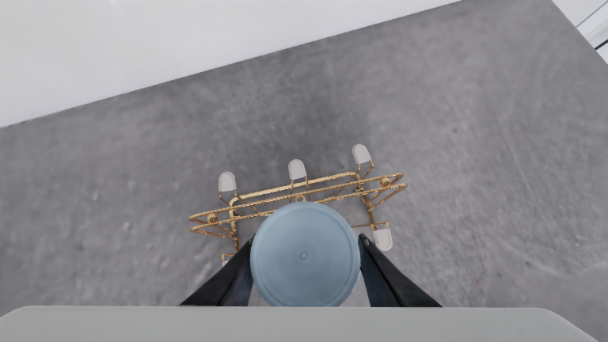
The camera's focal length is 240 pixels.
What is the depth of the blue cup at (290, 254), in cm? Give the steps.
True size: about 5.7 cm
Endpoints: (250, 254), (360, 254)
Size in the image = 360 - 250 = 110 px
Depth = focal length * true size / size in the image = 240 * 5.7 / 110 = 12.4 cm
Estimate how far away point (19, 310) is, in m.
0.024
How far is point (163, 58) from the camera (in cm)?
44.2
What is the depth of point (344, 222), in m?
0.129
